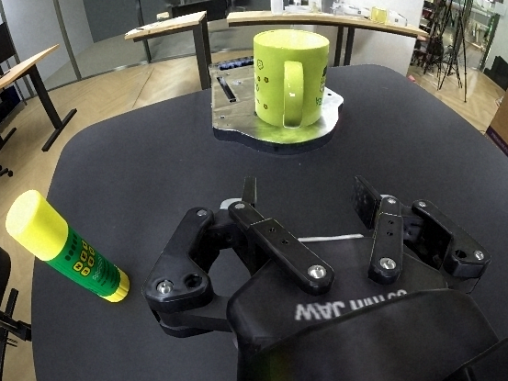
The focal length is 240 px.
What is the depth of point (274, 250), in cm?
8.1
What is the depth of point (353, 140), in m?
0.287
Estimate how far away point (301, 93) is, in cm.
20.6
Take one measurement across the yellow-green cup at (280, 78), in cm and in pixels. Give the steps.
Physical size ≈ 8.0 cm
Edge pixels: (254, 78), (326, 78)
Size in pixels = 326 - 254 = 72 px
